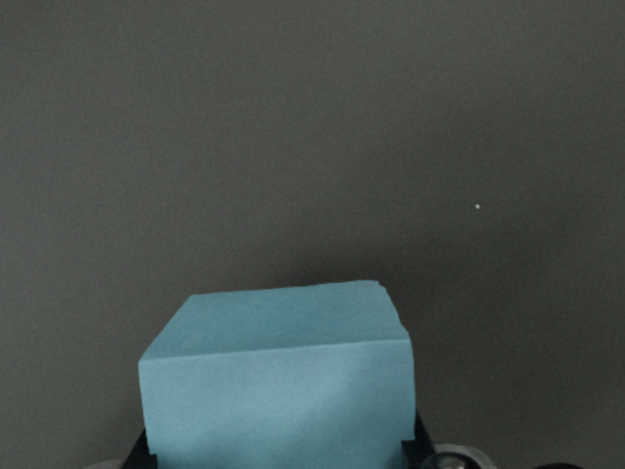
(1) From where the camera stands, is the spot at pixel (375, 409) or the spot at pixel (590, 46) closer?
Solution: The spot at pixel (375, 409).
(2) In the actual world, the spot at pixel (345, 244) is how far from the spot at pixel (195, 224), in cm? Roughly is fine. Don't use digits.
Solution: Seven centimetres.
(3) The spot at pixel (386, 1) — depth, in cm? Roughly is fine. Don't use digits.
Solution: Twenty-five centimetres.
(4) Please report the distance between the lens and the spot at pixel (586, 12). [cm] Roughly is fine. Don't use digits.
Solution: Twenty-seven centimetres.
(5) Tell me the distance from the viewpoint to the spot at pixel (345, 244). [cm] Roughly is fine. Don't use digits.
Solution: Twenty-five centimetres.
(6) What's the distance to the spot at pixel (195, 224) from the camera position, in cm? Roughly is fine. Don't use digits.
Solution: Twenty-four centimetres.
